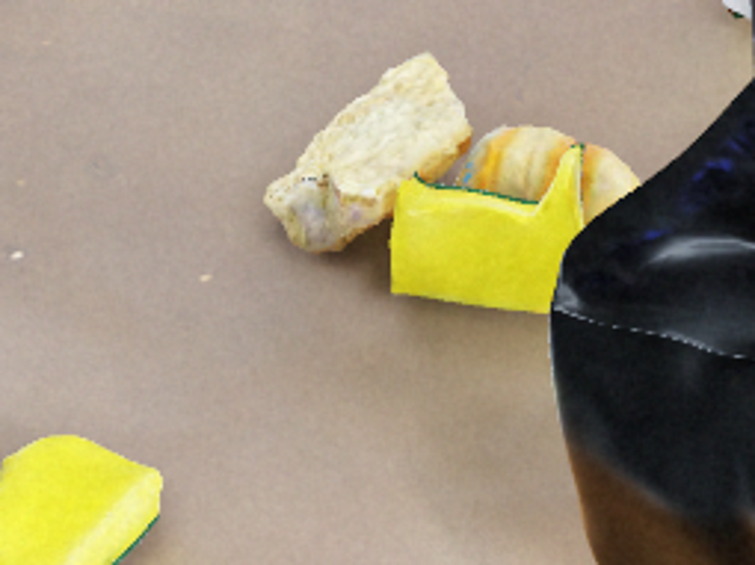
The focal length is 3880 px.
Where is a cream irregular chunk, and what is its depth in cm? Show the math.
Position in the image: (421, 102)
Endpoints: (287, 233), (452, 90)
Span in the image = sqrt((452 - 287)^2 + (233 - 90)^2) = 218 px
Actual span: about 8.4 cm
Distance from the camera = focal length * actual span / span in the image = 3880 * 8.4 / 218 = 149.5 cm
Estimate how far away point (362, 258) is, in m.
1.435
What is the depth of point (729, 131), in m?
1.163
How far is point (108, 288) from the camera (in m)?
1.430
